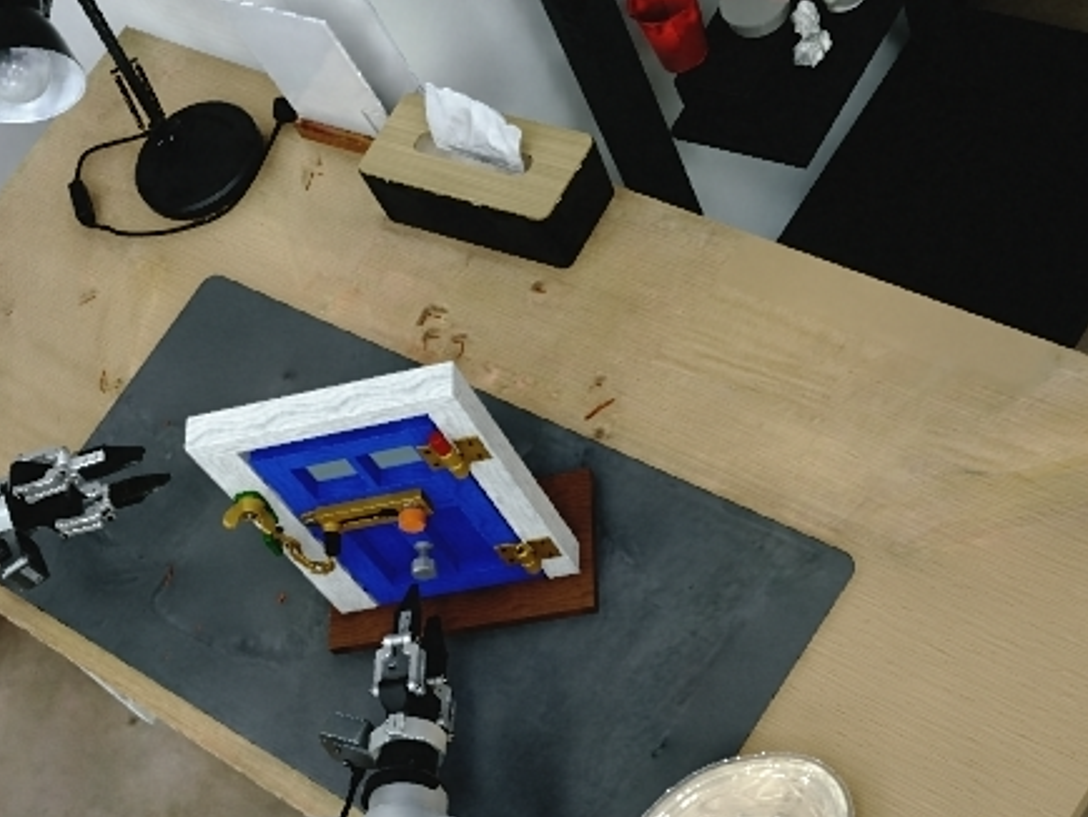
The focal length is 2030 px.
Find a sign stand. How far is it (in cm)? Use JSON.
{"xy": [279, 33], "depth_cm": 200.2}
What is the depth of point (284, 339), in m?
2.076
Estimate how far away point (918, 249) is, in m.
2.590
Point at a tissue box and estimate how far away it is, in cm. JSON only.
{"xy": [434, 209], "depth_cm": 200.5}
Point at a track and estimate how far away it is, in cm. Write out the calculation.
Pixel: (354, 517)
Opposite edges: (318, 521), (430, 500)
Apparent span = sqrt((430 - 318)^2 + (521 - 500)^2) = 114 px
Real span ≈ 9.9 cm
Depth = focal length * real span / apparent span = 2030 * 9.9 / 114 = 176.3 cm
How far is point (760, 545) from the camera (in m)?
1.747
